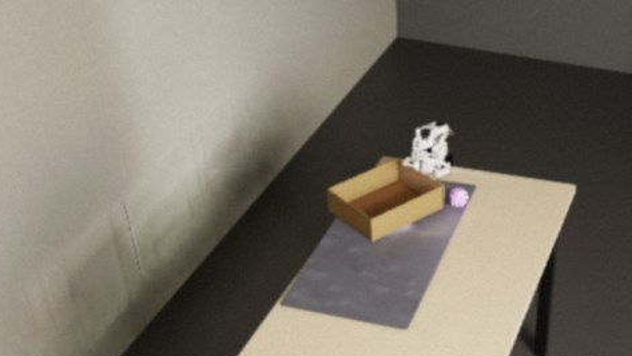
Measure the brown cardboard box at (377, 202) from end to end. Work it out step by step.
Actual size ≈ 33.7 cm
Edges: (340, 219), (431, 178)
Size in the image = √((431 - 340)² + (219 - 178)²) = 100 px
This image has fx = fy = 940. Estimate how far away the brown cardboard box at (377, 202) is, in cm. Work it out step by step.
Depth = focal length · actual size / size in the image = 940 · 33.7 / 100 = 316.8 cm
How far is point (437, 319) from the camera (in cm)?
268.7
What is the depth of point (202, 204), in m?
4.19
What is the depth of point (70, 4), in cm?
312.5
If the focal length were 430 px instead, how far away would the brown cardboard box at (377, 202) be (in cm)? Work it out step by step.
Depth = focal length · actual size / size in the image = 430 · 33.7 / 100 = 144.9 cm
